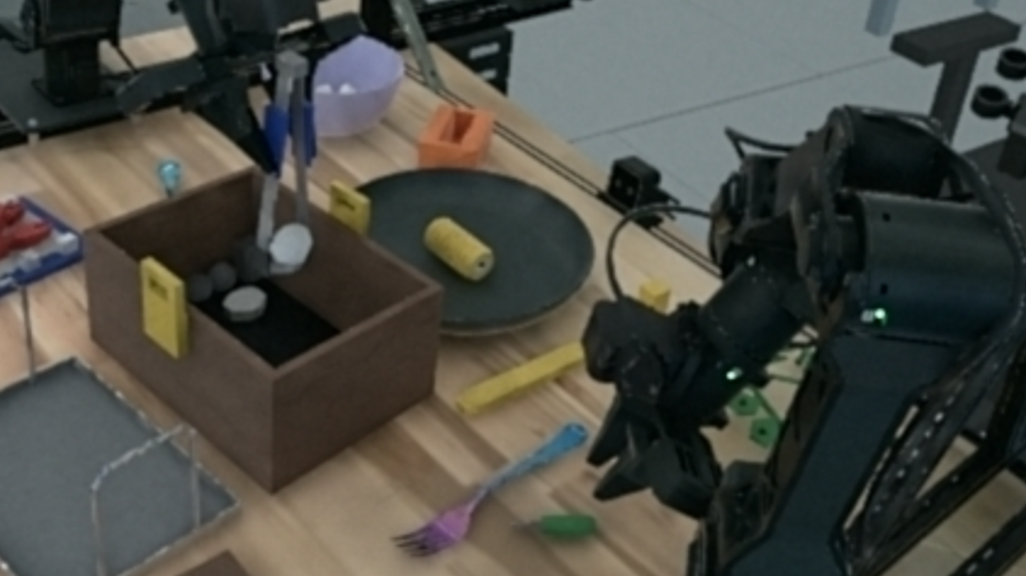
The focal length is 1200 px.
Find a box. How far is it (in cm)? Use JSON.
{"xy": [168, 292], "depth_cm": 83.4}
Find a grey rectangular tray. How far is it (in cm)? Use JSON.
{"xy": [61, 533], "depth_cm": 79.0}
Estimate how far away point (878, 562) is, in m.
0.83
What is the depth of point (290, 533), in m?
0.82
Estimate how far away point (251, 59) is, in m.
0.87
